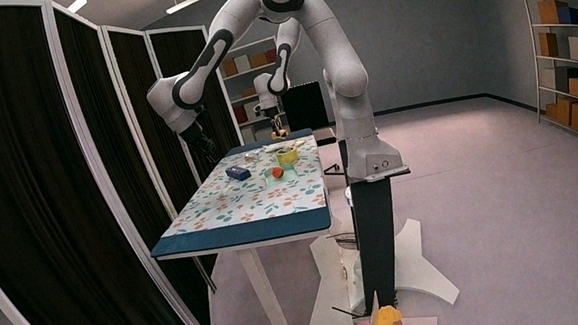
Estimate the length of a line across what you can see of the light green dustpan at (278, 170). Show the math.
Actual size ≈ 13.7 cm
Edge pixels: (263, 176), (293, 166)
Size in pixels = √((293 − 263)² + (176 − 166)²) = 32 px
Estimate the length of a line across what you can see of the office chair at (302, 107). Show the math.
Actual size ≈ 41.3 cm
Edge pixels: (285, 112), (324, 102)
Size in pixels = √((324 − 285)² + (112 − 102)²) = 40 px
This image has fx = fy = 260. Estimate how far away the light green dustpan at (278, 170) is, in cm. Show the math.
Depth = focal length × actual size / size in pixels = 260 × 13.7 / 32 = 111.3 cm
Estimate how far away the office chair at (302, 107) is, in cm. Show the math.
Depth = focal length × actual size / size in pixels = 260 × 41.3 / 40 = 268.4 cm
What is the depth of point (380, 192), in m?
0.853
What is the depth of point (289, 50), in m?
1.114
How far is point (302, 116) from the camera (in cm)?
262.3
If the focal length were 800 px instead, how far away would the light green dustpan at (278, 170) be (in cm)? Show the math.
Depth = focal length × actual size / size in pixels = 800 × 13.7 / 32 = 342.5 cm
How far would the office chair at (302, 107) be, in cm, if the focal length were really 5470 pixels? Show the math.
Depth = focal length × actual size / size in pixels = 5470 × 41.3 / 40 = 5647.8 cm
